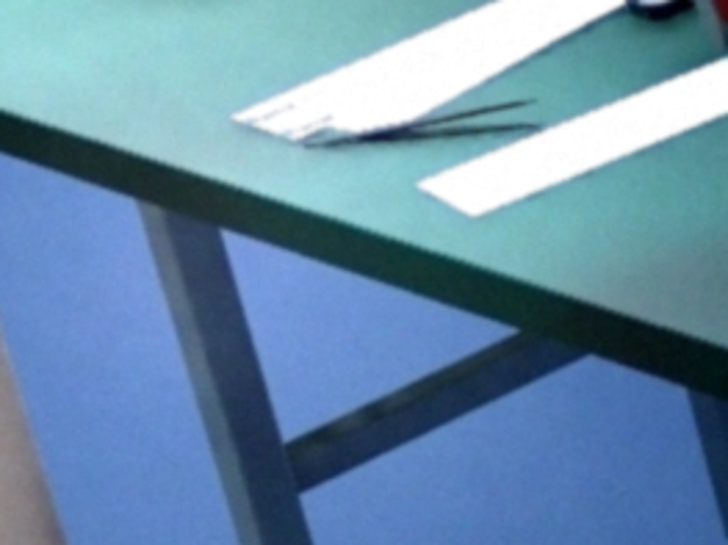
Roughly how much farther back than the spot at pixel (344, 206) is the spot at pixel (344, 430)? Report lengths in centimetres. roughly 118 cm
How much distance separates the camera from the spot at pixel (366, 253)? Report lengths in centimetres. roughly 267 cm
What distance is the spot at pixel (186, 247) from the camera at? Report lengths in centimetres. roughly 378 cm
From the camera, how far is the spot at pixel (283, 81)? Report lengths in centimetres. roughly 292 cm
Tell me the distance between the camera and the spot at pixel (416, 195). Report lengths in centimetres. roughly 269 cm
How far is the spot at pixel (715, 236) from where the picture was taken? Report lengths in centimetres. roughly 252 cm
